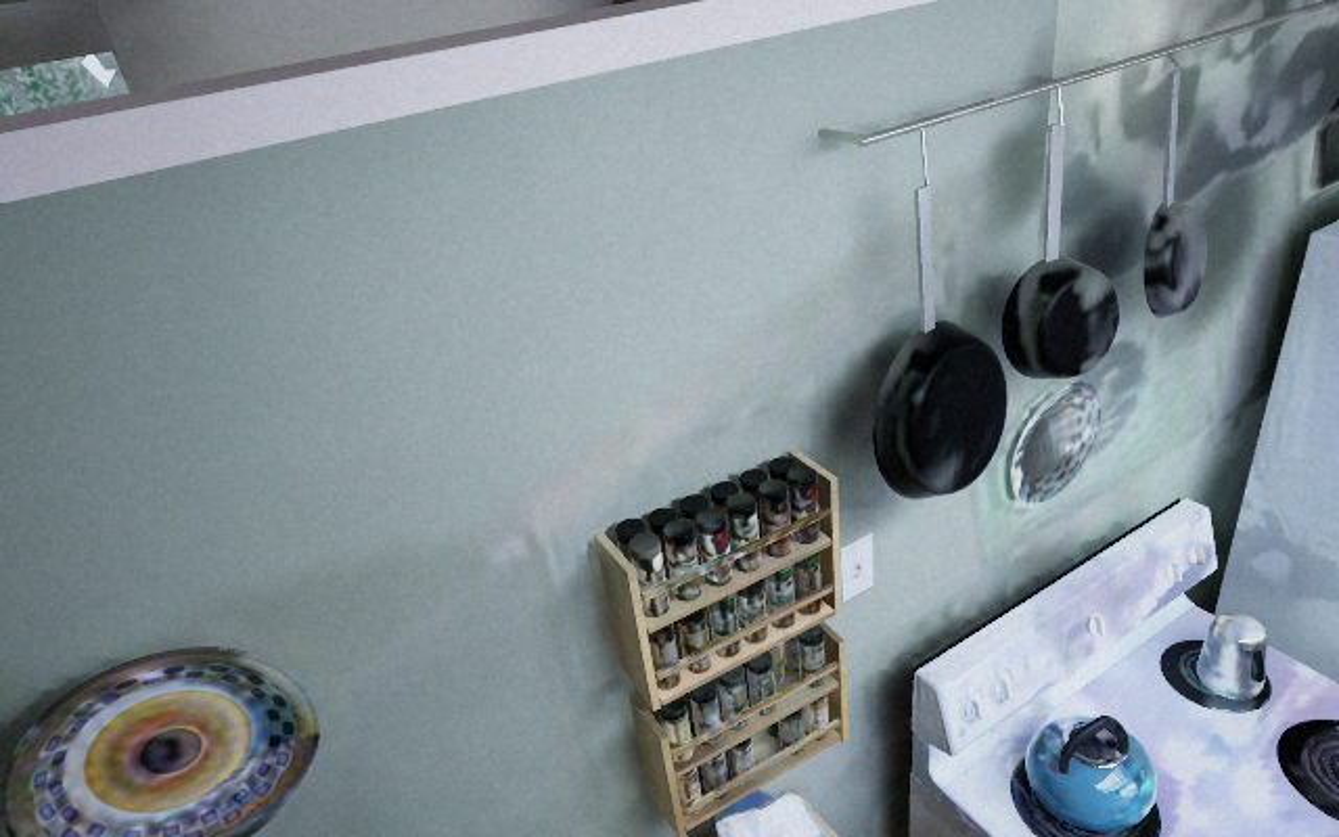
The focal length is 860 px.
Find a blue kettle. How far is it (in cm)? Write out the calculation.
Position in the image: (1088, 794)
Opposite edges: (1052, 812), (1130, 734)
Span in the image = √((1130 - 1052)² + (812 - 734)²) = 110 px
Physical span ≈ 18.6 cm
Distance = focal length · physical span / span in the image = 860 · 18.6 / 110 = 145.4 cm
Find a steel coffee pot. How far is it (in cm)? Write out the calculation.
Position in the image: (1222, 651)
Opposite edges: (1229, 698), (1235, 613)
Span in the image = √((1235 - 1229)² + (698 - 613)²) = 85 px
Physical span ≈ 16.1 cm
Distance = focal length · physical span / span in the image = 860 · 16.1 / 85 = 162.9 cm
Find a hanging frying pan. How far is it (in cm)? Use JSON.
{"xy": [915, 442], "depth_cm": 113.8}
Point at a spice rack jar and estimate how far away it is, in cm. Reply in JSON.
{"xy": [806, 496], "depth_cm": 117.1}
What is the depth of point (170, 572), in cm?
86.3
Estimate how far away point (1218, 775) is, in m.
1.504
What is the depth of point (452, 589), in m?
1.048
